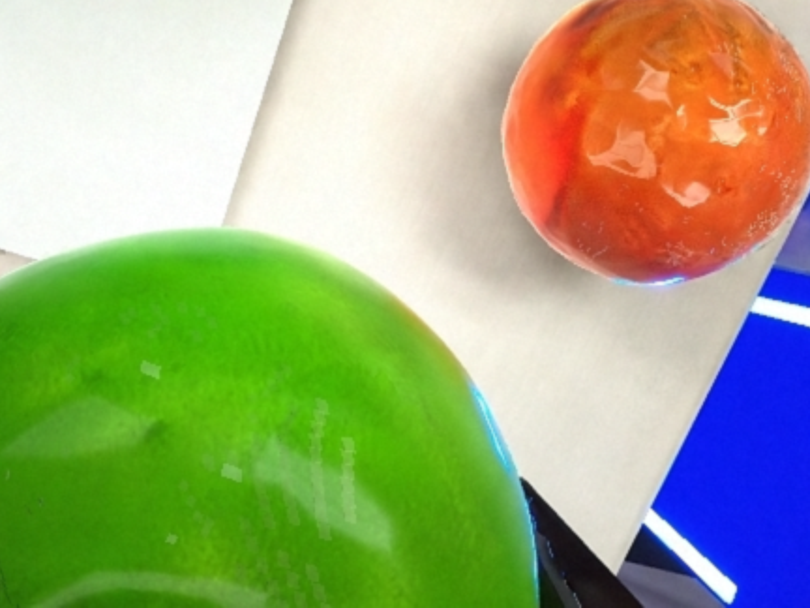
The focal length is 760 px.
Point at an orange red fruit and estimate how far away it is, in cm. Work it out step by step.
Pixel: (642, 173)
Edges: (553, 25), (769, 241)
Apparent size = √((769 - 553)² + (241 - 25)²) = 305 px
Actual size ≈ 7.3 cm
Depth = focal length × actual size / apparent size = 760 × 7.3 / 305 = 18.2 cm
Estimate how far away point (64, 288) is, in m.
0.071
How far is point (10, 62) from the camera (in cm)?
21.7
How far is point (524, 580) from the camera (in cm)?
7.3
